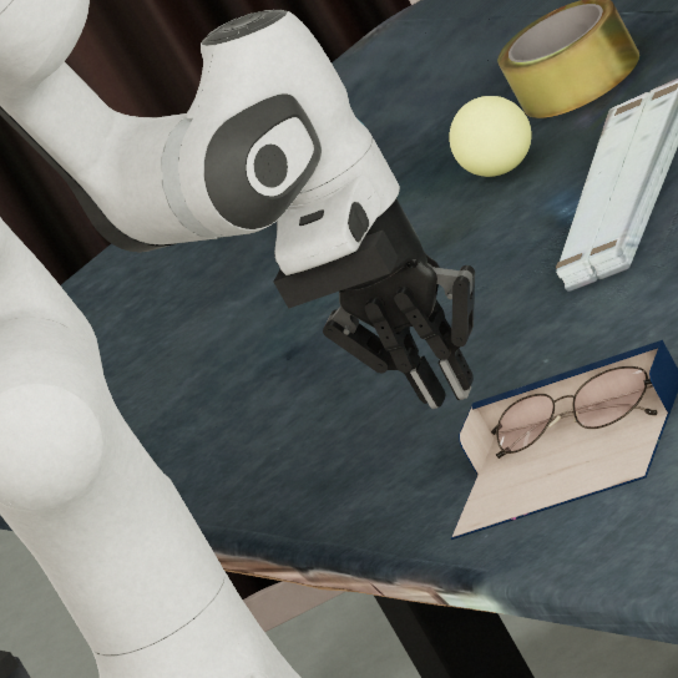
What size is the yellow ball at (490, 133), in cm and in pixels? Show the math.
Physical span ≈ 7.2 cm
Edge pixels: (490, 96), (490, 176)
Apparent span = 176 - 96 = 80 px
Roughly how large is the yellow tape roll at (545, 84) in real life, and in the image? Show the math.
Physical span ≈ 11.7 cm
Edge pixels: (511, 88), (625, 27)
Apparent span = √((625 - 511)² + (88 - 27)²) = 129 px
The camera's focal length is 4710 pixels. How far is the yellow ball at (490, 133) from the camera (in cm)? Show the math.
Distance from the camera = focal length × physical span / apparent span = 4710 × 7.2 / 80 = 423.9 cm
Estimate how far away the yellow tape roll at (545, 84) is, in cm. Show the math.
Distance from the camera = focal length × physical span / apparent span = 4710 × 11.7 / 129 = 427.2 cm
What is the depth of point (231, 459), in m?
3.941
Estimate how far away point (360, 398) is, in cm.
392.1
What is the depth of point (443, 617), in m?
4.537
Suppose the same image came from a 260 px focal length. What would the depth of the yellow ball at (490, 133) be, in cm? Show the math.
Distance from the camera = focal length × physical span / apparent span = 260 × 7.2 / 80 = 23.4 cm
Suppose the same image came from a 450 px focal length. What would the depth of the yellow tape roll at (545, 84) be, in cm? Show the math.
Distance from the camera = focal length × physical span / apparent span = 450 × 11.7 / 129 = 40.8 cm
